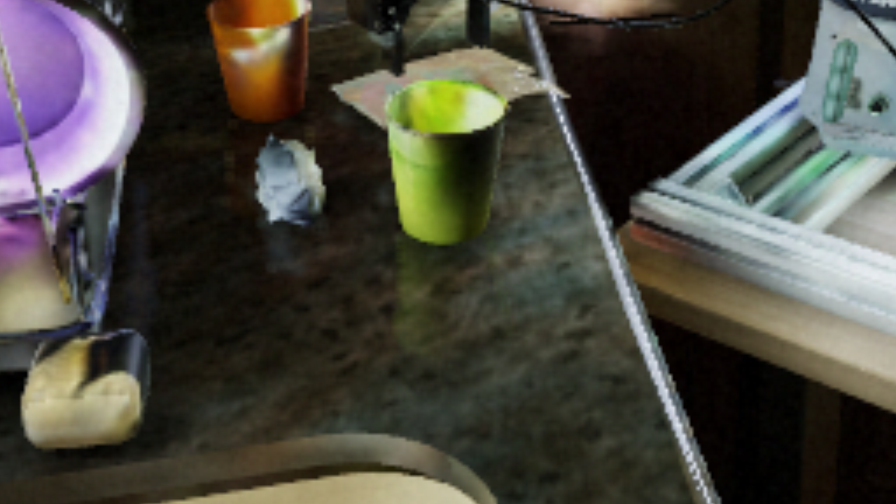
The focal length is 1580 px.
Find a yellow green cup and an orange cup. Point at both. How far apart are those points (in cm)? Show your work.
Yellow green cup: pixel (425, 155), depth ≈ 99.9 cm
Orange cup: pixel (257, 75), depth ≈ 117.9 cm
Difference in the image plane ≈ 13.3 cm
Depth difference = 117.9 - 99.9 = 18.0 cm
Distance = sqrt(difference in the image plane^2 + depth difference^2) = sqrt(13.3^2 + 18.0^2) = 22.4 cm
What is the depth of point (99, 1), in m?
1.143
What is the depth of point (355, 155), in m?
1.150
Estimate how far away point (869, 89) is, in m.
1.270
